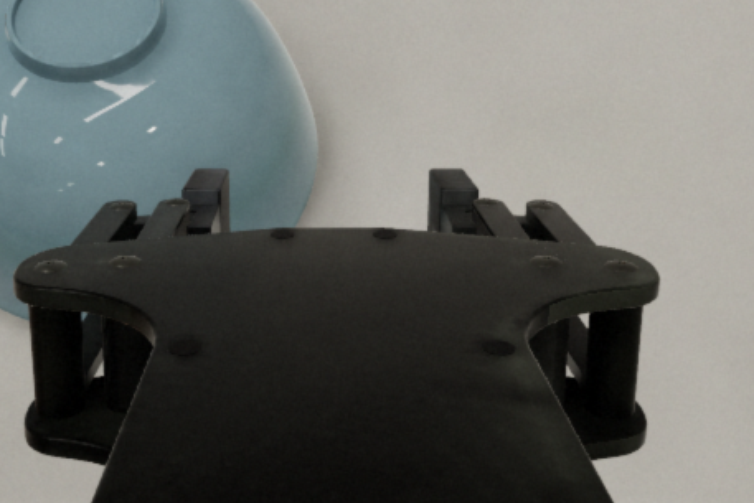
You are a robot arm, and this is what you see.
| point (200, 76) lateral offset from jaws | 0.038 m to the left |
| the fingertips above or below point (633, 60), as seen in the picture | below |
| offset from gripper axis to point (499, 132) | 0.068 m to the right, 0.013 m down |
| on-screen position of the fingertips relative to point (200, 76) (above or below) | below |
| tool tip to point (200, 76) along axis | 0.090 m |
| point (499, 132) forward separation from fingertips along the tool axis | 0.155 m |
